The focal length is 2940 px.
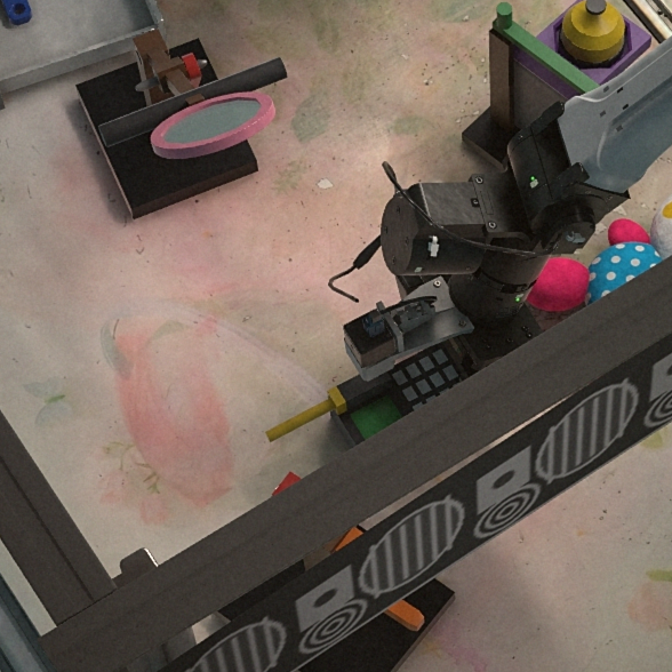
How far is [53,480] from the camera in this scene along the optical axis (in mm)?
2284

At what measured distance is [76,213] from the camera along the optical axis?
7.852 ft

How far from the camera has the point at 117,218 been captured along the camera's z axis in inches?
94.04

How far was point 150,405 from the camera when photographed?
2.309 m

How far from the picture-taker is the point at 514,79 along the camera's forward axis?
2327 mm

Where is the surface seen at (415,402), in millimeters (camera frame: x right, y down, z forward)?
(61, 52, 2263)

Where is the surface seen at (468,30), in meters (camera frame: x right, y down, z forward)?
(0.110, -0.255, 2.452)

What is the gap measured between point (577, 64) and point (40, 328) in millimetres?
475

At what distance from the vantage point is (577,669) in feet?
7.179

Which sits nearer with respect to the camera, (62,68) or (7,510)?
(7,510)

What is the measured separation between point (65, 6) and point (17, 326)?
0.298 metres

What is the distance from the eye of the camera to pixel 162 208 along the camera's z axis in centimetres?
239.0

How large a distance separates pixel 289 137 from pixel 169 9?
0.165 m

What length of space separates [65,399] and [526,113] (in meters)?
0.433

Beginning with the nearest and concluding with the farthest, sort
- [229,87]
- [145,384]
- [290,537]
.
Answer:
[290,537] → [229,87] → [145,384]

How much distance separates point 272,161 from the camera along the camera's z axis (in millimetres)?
2405

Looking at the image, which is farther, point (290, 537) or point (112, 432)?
point (112, 432)
